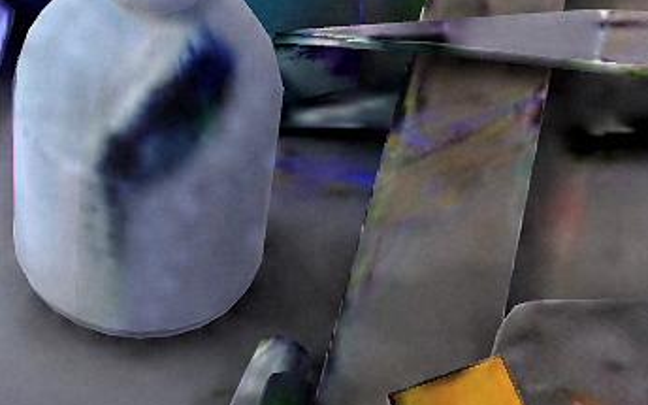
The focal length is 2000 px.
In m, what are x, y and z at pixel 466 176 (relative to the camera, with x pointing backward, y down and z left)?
(-0.349, -0.005, -0.025)

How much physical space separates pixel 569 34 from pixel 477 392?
129mm

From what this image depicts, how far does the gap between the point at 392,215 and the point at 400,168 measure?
1.1 centimetres

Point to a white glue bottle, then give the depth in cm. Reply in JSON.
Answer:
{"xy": [147, 36], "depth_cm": 29.9}

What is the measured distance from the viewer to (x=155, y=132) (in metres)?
0.301

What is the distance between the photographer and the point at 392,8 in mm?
402

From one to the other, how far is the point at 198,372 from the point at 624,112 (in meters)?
0.107

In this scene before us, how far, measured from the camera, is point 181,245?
316mm

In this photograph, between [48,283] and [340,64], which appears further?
[340,64]

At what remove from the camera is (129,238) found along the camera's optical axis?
1.029 feet

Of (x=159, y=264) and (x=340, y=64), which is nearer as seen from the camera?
(x=159, y=264)

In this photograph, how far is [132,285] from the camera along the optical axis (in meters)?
0.322

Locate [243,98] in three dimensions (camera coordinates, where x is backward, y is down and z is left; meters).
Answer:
(-0.307, -0.016, 0.012)

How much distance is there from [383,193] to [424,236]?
0.038 feet

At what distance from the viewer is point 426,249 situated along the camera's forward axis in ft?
1.103

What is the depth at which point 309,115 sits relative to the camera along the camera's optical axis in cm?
37.7

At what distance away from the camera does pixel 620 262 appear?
0.359 meters
